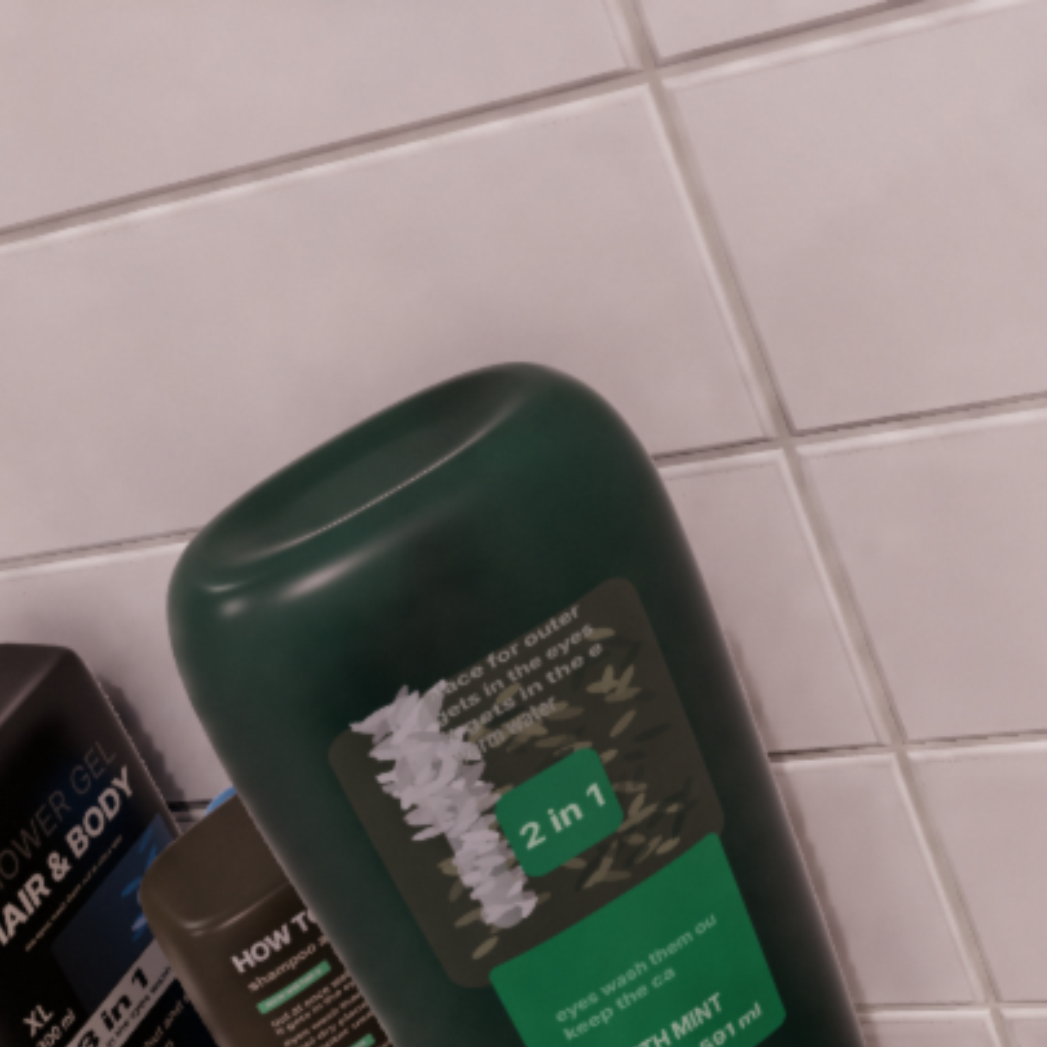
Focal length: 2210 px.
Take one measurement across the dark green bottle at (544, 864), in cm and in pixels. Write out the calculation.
Real span ≈ 8.2 cm
Edges: (336, 954), (771, 767)
Span in the image = √((771 − 336)² + (954 − 767)²) = 473 px
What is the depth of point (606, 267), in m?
0.389
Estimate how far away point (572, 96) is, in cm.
37.2
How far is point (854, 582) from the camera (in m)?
0.414
